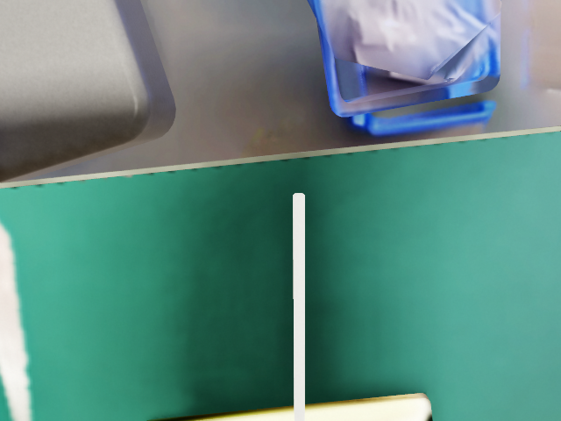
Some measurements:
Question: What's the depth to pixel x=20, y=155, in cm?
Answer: 62.5

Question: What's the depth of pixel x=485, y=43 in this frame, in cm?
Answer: 68.6

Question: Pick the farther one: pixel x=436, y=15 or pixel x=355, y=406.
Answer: pixel x=436, y=15

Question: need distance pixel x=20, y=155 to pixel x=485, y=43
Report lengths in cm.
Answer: 73.4

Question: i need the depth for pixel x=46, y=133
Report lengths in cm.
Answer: 62.0

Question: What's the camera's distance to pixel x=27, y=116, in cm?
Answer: 61.4

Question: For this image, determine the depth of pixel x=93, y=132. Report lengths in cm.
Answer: 62.1

